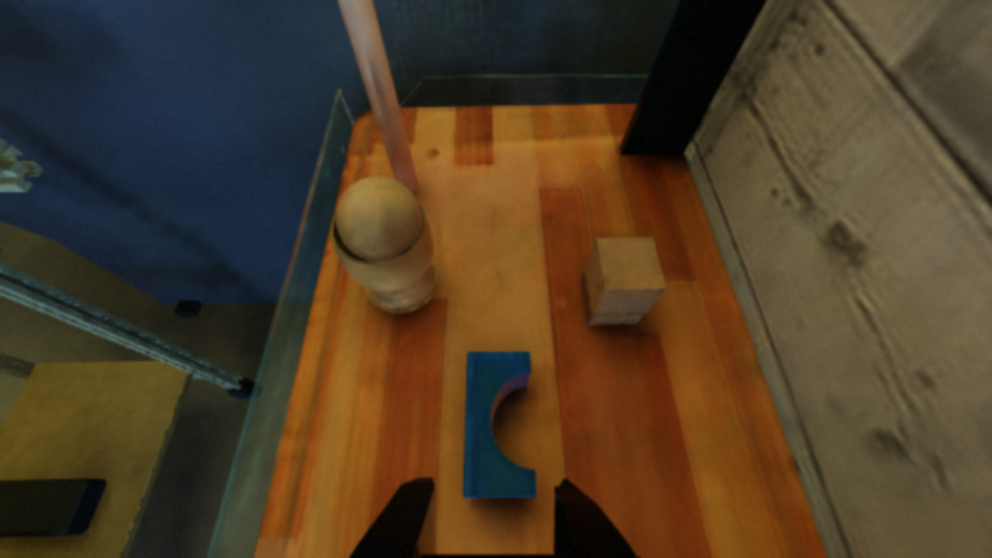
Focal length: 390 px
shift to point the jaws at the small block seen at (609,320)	63 mm right, 46 mm up.
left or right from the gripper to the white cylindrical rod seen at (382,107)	Left.
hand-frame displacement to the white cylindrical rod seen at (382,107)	61 mm left, 160 mm up, 96 mm forward.
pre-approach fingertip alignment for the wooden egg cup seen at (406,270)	42 mm left, 75 mm up.
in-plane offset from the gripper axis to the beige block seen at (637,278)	68 mm right, 71 mm up.
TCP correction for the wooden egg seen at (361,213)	57 mm left, 101 mm up.
